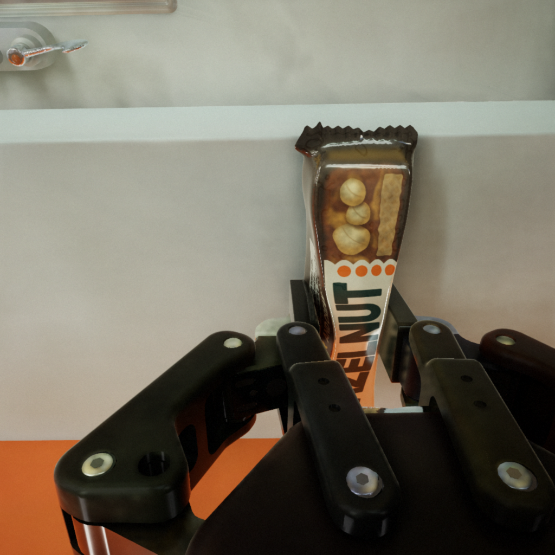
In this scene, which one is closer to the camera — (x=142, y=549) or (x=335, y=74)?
(x=142, y=549)

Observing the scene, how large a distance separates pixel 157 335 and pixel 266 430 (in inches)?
4.15

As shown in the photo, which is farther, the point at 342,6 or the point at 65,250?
the point at 342,6

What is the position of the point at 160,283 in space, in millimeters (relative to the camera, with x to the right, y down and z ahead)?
(-48, 2, 187)

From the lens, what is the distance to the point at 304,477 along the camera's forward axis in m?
0.083

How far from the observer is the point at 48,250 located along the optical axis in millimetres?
174

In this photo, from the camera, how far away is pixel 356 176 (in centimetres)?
12.7

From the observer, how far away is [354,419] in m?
0.088

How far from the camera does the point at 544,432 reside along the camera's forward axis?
123mm

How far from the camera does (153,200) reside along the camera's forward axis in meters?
0.158

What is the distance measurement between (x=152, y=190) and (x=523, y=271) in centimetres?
14.7

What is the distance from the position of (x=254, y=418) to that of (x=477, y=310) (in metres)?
0.120

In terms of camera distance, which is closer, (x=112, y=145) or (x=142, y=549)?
(x=142, y=549)

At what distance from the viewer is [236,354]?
0.384 ft

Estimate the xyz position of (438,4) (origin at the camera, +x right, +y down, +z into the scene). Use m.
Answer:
(0.200, -0.340, 0.566)

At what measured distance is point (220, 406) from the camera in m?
0.124

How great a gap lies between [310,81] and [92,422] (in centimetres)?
52.7

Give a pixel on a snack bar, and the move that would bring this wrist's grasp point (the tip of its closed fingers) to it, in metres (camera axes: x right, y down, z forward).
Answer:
(355, 162), offset (-0.002, -0.041, -0.048)

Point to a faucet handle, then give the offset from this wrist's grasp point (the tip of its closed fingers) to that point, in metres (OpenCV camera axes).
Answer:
(16, 55), offset (-0.334, -0.273, 0.366)
